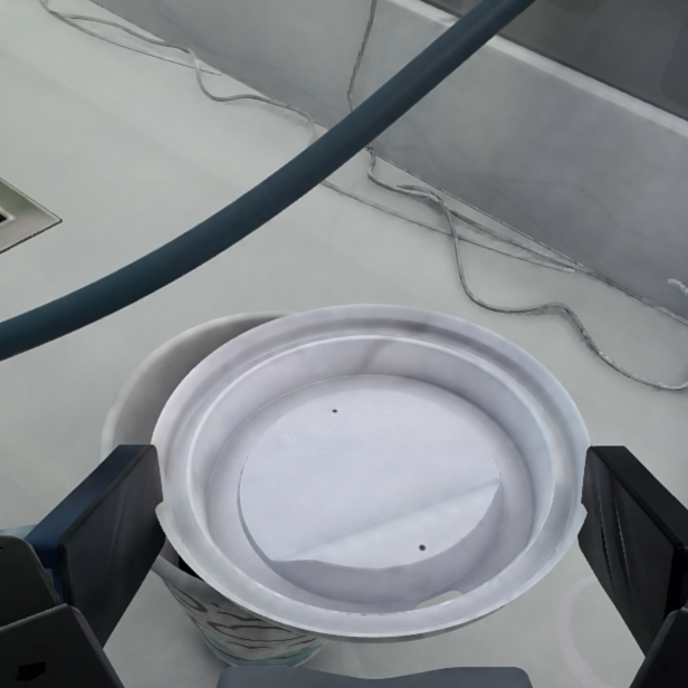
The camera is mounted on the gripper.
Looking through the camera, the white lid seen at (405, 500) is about 13.9 cm away.
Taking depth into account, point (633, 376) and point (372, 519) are 26.4 cm apart.
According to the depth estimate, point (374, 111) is 15.4 cm from the camera.
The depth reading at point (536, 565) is 11.6 cm.
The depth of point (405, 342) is 16.8 cm.
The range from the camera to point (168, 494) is 13.1 cm.
